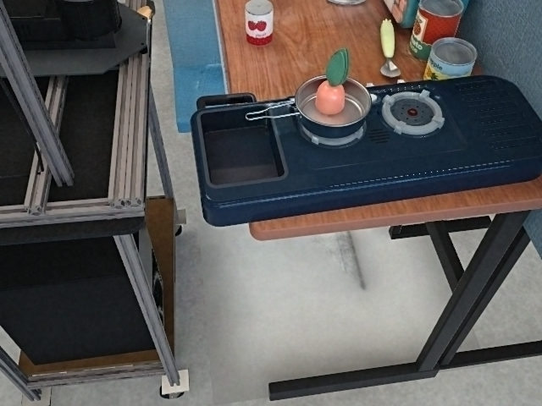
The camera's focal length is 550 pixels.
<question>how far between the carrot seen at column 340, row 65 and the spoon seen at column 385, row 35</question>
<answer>26.9 cm.</answer>
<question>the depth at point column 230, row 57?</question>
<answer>89.1 cm.</answer>
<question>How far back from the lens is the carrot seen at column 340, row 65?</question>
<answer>67.7 cm.</answer>
